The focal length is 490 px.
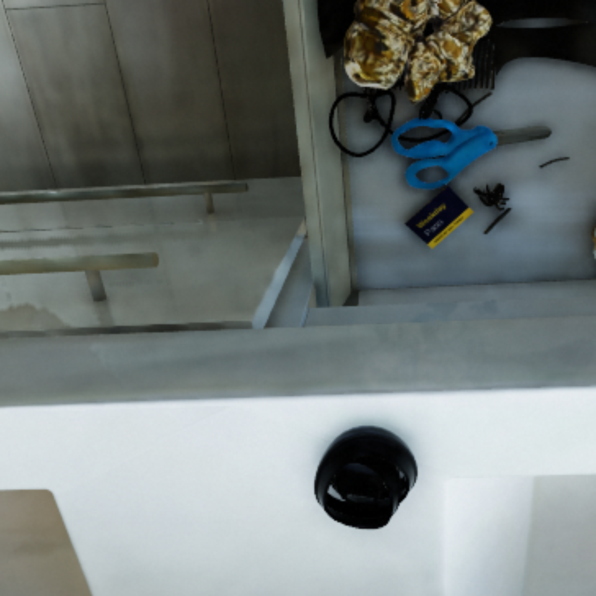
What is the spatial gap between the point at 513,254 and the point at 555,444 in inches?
10.21

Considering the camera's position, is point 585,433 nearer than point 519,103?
Yes

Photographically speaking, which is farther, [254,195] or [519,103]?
[254,195]

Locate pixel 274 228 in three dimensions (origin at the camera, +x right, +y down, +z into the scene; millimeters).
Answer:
(-19, -67, 479)

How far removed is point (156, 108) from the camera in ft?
3.448

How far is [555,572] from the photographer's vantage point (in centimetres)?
41.8

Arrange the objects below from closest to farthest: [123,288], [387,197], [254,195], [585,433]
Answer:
[585,433] → [123,288] → [387,197] → [254,195]

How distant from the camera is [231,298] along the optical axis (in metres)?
0.334

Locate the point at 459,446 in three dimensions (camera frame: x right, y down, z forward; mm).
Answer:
(77, 69, 226)

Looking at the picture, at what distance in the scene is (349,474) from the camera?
22.2 centimetres

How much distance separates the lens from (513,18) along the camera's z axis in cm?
35.9

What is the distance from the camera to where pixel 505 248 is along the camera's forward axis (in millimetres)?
437

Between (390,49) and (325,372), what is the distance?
0.746 ft

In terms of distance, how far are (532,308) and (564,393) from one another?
0.136 metres

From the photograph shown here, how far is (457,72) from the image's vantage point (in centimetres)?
34.7

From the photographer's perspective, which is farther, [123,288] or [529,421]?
[123,288]

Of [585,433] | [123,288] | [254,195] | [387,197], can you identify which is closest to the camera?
[585,433]

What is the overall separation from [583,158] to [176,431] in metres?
0.386

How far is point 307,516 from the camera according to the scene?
0.257 m

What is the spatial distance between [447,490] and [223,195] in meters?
0.494

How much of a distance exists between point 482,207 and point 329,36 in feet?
0.635

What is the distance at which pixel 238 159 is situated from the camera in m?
1.068

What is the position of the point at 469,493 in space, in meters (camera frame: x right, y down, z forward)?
(0.095, 0.107, 0.265)
